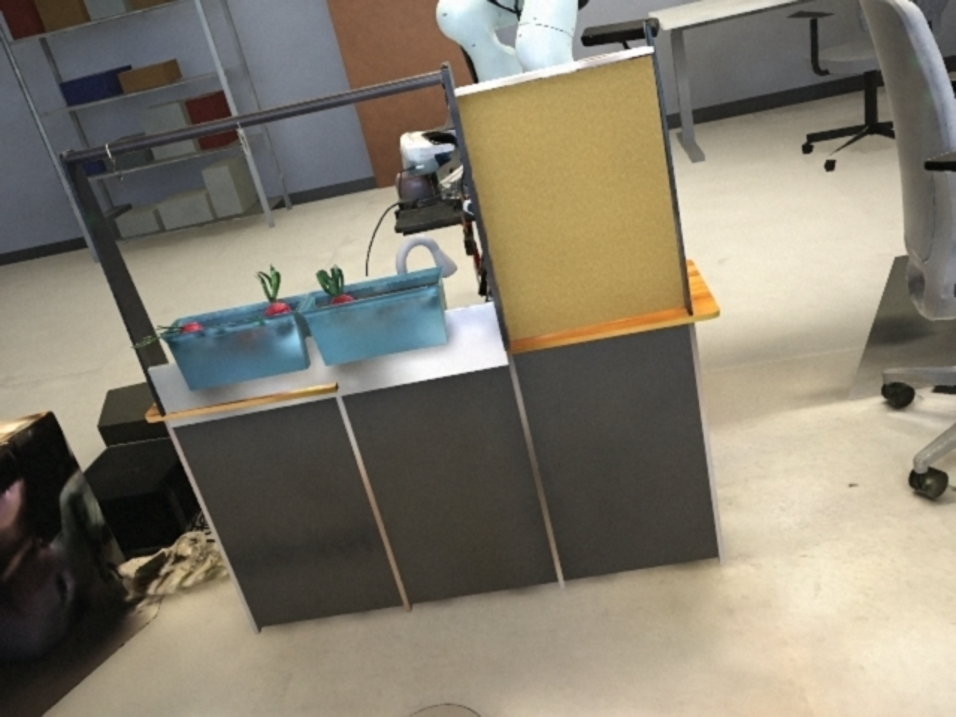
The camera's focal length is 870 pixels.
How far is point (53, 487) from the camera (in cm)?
206.8
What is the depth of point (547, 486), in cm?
174.0
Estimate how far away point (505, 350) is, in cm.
160.8
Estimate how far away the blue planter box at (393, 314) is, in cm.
156.5
